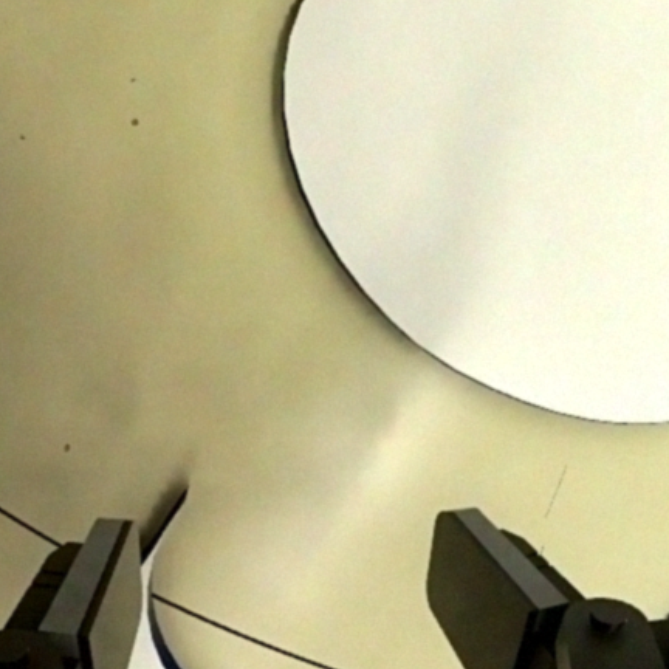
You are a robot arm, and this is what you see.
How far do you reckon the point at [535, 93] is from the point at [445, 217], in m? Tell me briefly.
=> About 0.042m, straight-line.
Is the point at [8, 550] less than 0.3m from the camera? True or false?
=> true
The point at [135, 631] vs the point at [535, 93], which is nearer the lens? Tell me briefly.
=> the point at [135, 631]
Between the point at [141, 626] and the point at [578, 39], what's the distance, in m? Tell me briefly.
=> About 0.194m.
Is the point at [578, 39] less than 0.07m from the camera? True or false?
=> false
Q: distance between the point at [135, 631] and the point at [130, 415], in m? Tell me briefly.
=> 0.057m or so.
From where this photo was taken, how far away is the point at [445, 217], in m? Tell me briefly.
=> 0.130m or so.
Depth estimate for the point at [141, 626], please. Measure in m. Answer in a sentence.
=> The point at [141, 626] sits about 0.130m away.
